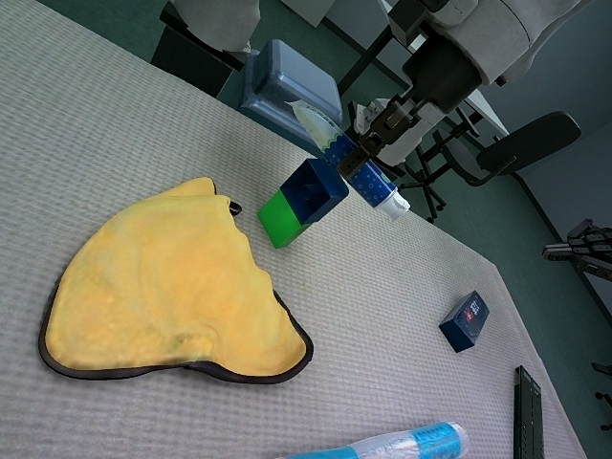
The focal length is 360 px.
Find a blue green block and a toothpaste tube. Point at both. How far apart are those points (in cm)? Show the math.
Blue green block: at (313, 176), depth ≈ 50.0 cm
Toothpaste tube: at (312, 117), depth ≈ 42.1 cm
Offset across the image ≈ 5.8 cm
Depth offset = 50.0 - 42.1 = 7.9 cm
Distance = √(offset across the image² + depth offset²) = √(5.8² + 7.9²) = 9.8 cm
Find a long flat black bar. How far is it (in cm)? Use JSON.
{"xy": [530, 404], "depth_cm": 69.8}
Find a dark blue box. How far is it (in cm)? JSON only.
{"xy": [469, 317], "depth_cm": 69.1}
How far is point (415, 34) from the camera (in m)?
0.402
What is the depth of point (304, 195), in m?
0.481
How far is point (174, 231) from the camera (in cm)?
35.9
